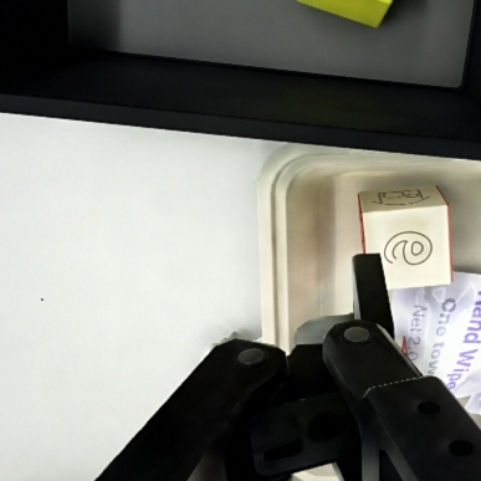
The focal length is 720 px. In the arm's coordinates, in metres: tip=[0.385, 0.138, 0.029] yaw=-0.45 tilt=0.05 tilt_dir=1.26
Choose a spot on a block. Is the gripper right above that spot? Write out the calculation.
Block: pixel (420, 221)
Where the gripper would land: (416, 181)
Gap right in the image ≈ -0.002 m
Gap up in the image ≈ -0.007 m
Image right, in the arm's axes = (cos(yaw), sin(yaw)) = (cos(-0.45), sin(-0.45)) = (0.900, -0.435)
Image up, in the arm's axes = (-sin(yaw), cos(yaw)) = (0.435, 0.900)
Move = gap right · image right + gap up · image up = -0.002 · (0.900, -0.435) + (-0.007) · (0.435, 0.900) = (-0.005, -0.005) m
Target = tip + move = (0.385, 0.138) + (-0.005, -0.005) = (0.380, 0.133) m
Length of the move = √((-0.005)² + (-0.005)²) = 0.007 m
Lined up (within 0.02 m)? 0.007 < 0.02, so yes
